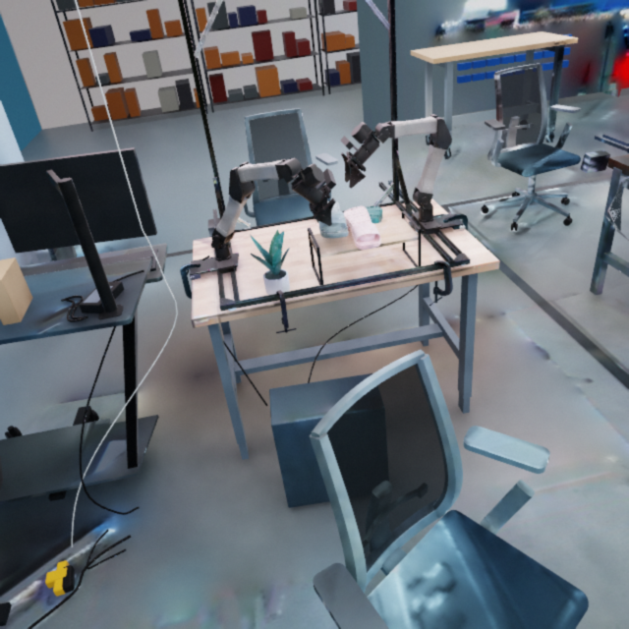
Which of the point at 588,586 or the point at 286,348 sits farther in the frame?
the point at 286,348

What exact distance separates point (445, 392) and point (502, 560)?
1.354 meters

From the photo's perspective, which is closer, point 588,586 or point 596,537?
point 588,586

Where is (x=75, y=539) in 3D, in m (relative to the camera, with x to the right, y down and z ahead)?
(-1.010, 0.947, 2.385)

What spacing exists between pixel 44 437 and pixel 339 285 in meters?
1.664

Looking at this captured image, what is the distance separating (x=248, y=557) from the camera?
7.276 feet

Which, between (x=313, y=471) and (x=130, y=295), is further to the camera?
(x=313, y=471)

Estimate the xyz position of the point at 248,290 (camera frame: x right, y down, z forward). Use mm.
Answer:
(-266, -97, 2270)

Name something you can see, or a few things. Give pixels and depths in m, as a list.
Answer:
- pink slipper (365, 227): 2.162 m
- office chair (385, 417): 1.427 m
- grey slipper (344, 231): 2.148 m
- wooden shelf (401, 227): 2.269 m
- green plant (277, 275): 2.196 m

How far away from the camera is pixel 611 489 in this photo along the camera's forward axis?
90.23 inches

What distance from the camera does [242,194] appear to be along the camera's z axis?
84.62 inches

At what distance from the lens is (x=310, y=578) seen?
6.940ft

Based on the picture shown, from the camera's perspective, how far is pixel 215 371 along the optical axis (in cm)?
325.6

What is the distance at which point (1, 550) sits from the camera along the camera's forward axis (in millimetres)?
2376

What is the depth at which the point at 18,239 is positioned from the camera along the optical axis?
6.997 feet

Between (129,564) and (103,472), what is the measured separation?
0.435 m

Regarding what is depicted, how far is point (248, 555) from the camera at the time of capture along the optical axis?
222.5 centimetres

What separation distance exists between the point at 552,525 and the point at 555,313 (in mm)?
1527
